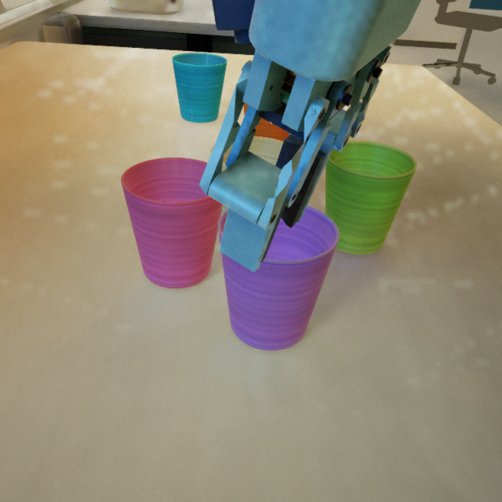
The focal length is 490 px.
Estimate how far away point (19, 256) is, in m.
0.41
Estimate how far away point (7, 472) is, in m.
0.25
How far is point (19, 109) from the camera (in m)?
0.71
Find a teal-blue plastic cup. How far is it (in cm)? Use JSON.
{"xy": [190, 67], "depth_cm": 65.2}
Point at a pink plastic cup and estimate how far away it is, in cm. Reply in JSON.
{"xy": [176, 230], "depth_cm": 34.2}
